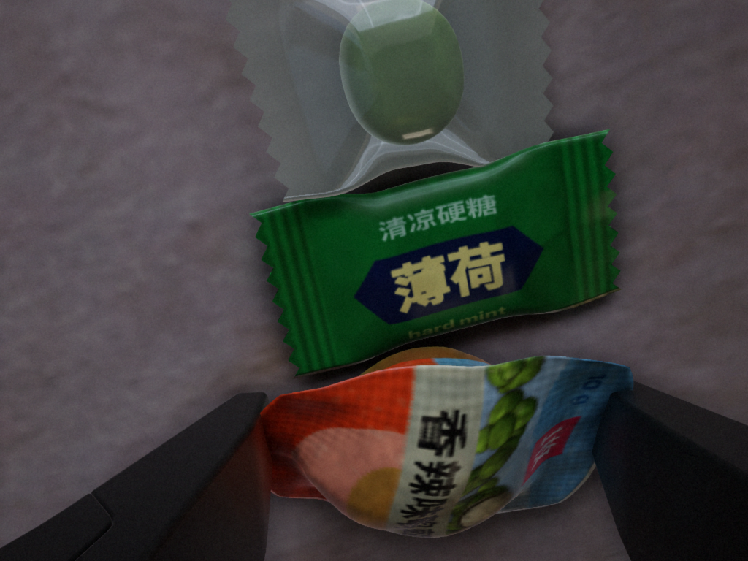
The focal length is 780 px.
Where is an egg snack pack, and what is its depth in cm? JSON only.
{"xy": [403, 473], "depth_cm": 9.3}
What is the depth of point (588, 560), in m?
0.13
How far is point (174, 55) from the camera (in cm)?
9.8
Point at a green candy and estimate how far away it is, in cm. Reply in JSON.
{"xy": [473, 257], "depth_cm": 10.2}
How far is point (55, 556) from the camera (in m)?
0.06
